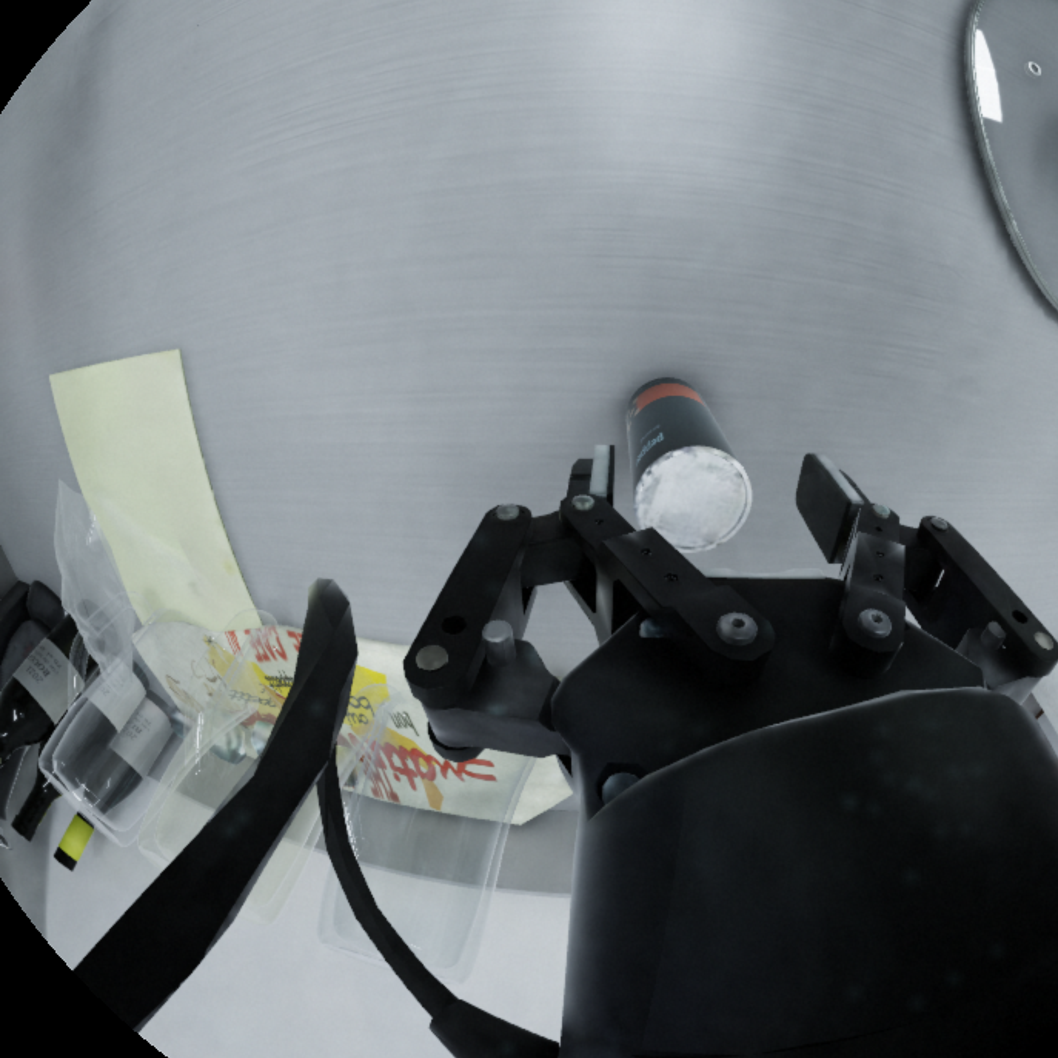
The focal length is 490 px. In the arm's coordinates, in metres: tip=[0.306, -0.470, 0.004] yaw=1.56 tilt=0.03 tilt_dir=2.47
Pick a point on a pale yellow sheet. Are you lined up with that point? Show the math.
Pale yellow sheet: at (167, 493)
Where the gripper would land: (680, 404)
Gap right in the picture ≈ -0.362 m
Gap up in the picture ≈ -0.058 m
Picture right, in the arm's axes = (cos(yaw), sin(yaw)) = (cos(1.56), sin(1.56)) = (0.011, 1.000)
Picture up, in the arm's axes = (-sin(yaw), cos(yaw)) = (-1.000, 0.011)
Move = gap right · picture right + gap up · picture up = -0.362 · (0.011, 1.000) + (-0.058) · (-1.000, 0.011) = (0.054, -0.363) m
Goal = tip + move = (0.306, -0.470) + (0.054, -0.363) = (0.360, -0.833) m
Distance to move = √(0.054² + (-0.363)²) = 0.367 m
Lined up (within 0.02 m)? 0.367 ≥ 0.02, so no
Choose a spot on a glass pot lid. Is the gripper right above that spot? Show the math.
Glass pot lid: at (1054, 214)
Where the gripper would land: (680, 404)
Gap right in the picture ≈ 0.206 m
Gap up in the picture ≈ 0.138 m
Picture right, in the arm's axes = (cos(yaw), sin(yaw)) = (cos(1.56), sin(1.56)) = (0.011, 1.000)
Picture up, in the arm's axes = (-sin(yaw), cos(yaw)) = (-1.000, 0.011)
Move = gap right · picture right + gap up · picture up = 0.206 · (0.011, 1.000) + 0.138 · (-1.000, 0.011) = (-0.136, 0.208) m
Goal = tip + move = (0.306, -0.470) + (-0.136, 0.208) = (0.170, -0.262) m
Distance to move = √((-0.136)² + 0.208²) = 0.249 m
Lined up (within 0.02 m)? 0.249 ≥ 0.02, so no
